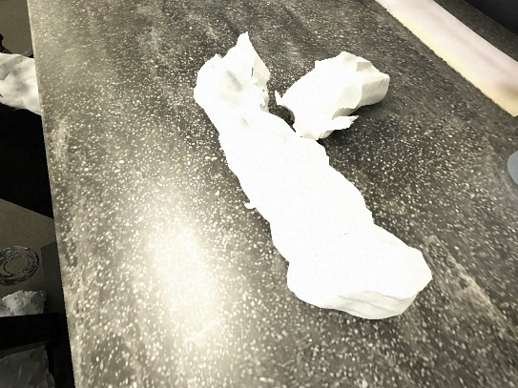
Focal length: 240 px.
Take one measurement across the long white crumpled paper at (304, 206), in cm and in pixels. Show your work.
True size: about 23.5 cm
Edges: (198, 72), (391, 316)
Size in the image = sqrt((391 - 198)^2 + (316 - 72)^2) = 311 px
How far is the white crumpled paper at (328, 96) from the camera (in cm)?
23.5
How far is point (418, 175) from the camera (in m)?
0.24
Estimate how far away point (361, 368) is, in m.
0.17
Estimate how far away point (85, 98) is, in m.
0.28
